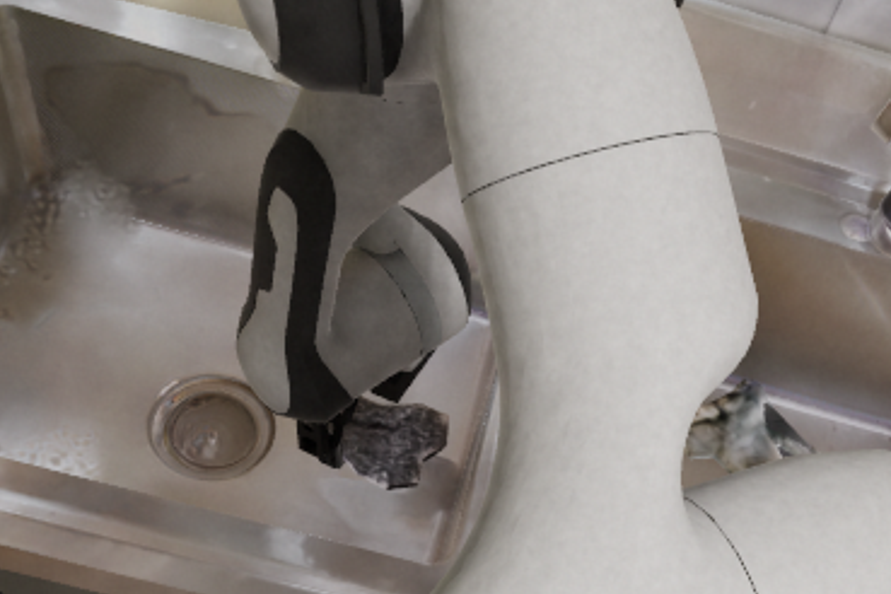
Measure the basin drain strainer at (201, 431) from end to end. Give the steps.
Real span ≈ 8.5 cm
Edges: (167, 431), (260, 431)
Span in the image = 260 − 167 = 93 px
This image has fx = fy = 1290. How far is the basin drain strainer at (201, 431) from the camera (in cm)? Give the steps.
Depth = focal length × real span / span in the image = 1290 × 8.5 / 93 = 117.9 cm
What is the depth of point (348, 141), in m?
0.747
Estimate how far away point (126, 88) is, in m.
1.139
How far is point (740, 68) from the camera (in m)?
1.119
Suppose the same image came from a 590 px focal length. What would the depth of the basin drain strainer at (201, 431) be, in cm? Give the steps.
Depth = focal length × real span / span in the image = 590 × 8.5 / 93 = 53.9 cm
